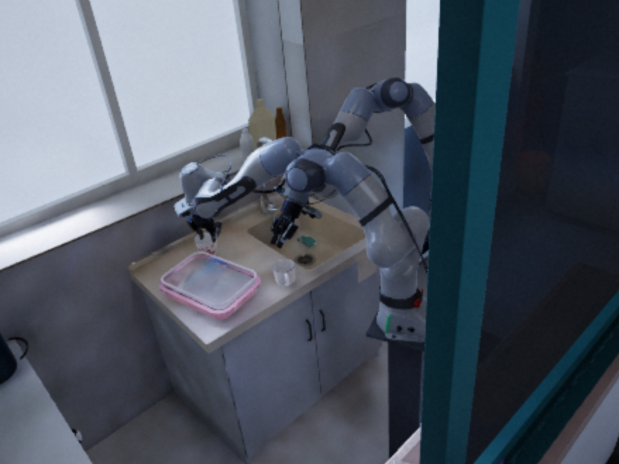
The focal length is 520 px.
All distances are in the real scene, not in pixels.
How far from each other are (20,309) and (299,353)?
1054 mm

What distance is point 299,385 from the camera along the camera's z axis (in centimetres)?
216.6

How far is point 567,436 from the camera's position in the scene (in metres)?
1.33

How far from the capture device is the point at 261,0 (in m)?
2.26

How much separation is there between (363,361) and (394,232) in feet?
3.85

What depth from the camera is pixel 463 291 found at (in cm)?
77.2

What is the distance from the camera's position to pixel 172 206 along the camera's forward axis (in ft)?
7.04

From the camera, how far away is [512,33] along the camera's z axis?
0.62m

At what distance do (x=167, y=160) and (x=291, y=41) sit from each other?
0.75 m

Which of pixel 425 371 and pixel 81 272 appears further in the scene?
pixel 81 272

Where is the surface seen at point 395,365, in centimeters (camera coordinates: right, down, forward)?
(28.5, 44.7, 175.9)

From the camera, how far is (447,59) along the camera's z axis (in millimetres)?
618

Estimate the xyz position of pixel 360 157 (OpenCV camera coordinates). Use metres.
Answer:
(0.253, -0.376, 2.639)

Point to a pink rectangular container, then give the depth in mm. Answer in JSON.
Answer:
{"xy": [181, 298], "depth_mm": 1841}

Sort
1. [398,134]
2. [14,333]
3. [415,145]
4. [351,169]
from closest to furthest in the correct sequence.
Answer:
1. [351,169]
2. [14,333]
3. [398,134]
4. [415,145]

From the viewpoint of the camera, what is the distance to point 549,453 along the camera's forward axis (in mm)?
1293

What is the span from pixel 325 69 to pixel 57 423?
1679 mm

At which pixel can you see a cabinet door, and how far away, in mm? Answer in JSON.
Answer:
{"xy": [267, 394], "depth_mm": 2027}

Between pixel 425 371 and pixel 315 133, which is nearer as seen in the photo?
pixel 425 371
